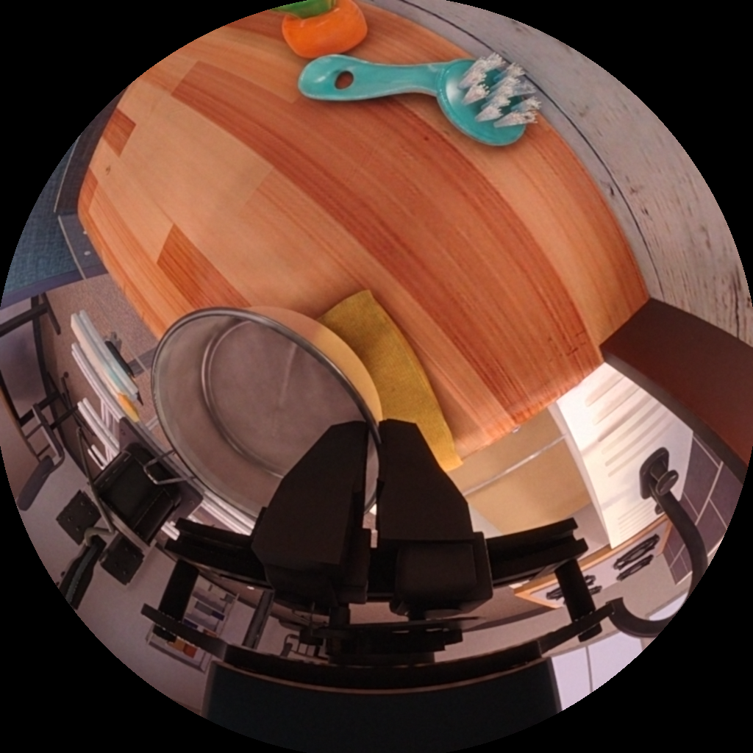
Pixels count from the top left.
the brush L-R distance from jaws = Right: 1.3 inches.
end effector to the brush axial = 1.1 inches.
